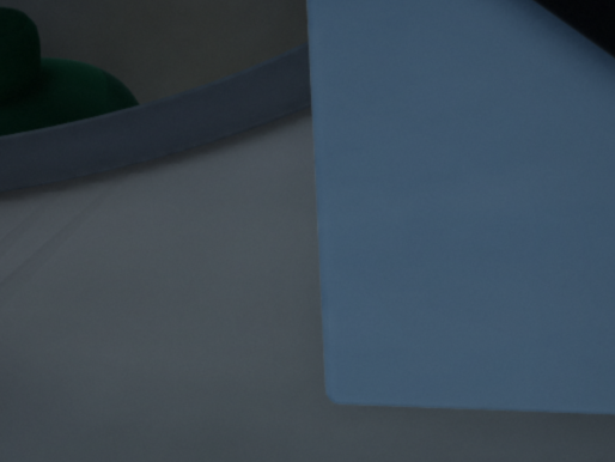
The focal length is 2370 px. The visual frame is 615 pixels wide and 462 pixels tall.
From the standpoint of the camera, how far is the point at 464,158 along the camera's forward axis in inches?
5.59

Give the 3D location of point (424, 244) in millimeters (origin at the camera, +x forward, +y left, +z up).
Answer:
(145, -7, -1)

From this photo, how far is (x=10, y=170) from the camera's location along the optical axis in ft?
0.786

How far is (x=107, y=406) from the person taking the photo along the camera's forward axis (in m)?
0.204

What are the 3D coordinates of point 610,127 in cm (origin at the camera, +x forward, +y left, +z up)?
(14.0, -1.8, 0.6)

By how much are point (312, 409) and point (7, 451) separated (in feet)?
0.085

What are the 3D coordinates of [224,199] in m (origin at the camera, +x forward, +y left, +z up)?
(0.235, 0.008, 0.003)

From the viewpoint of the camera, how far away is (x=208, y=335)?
0.698ft

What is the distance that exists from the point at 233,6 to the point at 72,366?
155 millimetres

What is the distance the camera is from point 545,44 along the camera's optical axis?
0.137 meters

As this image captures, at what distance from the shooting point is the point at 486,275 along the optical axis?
14.6cm

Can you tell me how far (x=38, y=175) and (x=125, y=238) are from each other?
0.049 feet

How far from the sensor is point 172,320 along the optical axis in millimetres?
215

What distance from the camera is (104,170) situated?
23.9 centimetres

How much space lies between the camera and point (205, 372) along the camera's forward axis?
207 mm
